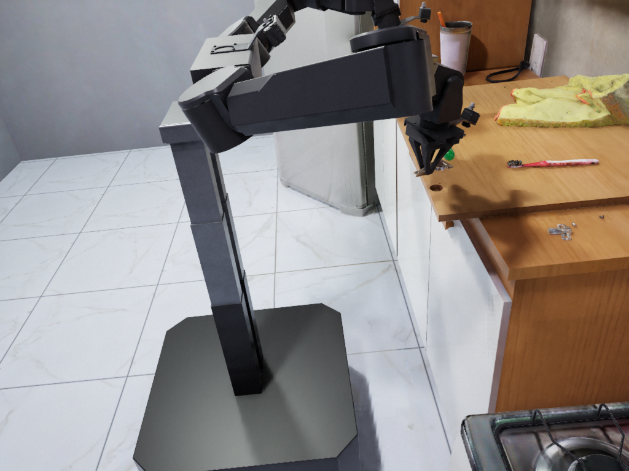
> Say which is nearer to the lens: the yellow cloth @ (599, 95) or the stove grate @ (537, 422).
stove grate
> Say which is nearer to the lens: pixel (496, 304) or the counter door @ (470, 332).
pixel (496, 304)
> Say which is nearer to the lens: pixel (244, 57) or pixel (40, 450).
pixel (244, 57)
> Say which is nearer to the lens: pixel (472, 369) or pixel (304, 16).
pixel (472, 369)
> Say which is nearer to the lens: pixel (465, 284) or pixel (316, 29).
pixel (465, 284)
> Tell me how far it is between the stove grate @ (537, 422) and the counter door @ (470, 332). [cm] A rough figure will do.
46
> Compute the norm of the vector from the yellow cloth @ (599, 95) to pixel (472, 369). [cm] A rough figure will do.
69
> Between pixel (316, 29) and pixel (465, 284), what's the distance? [cm] A rough figure will do.
164
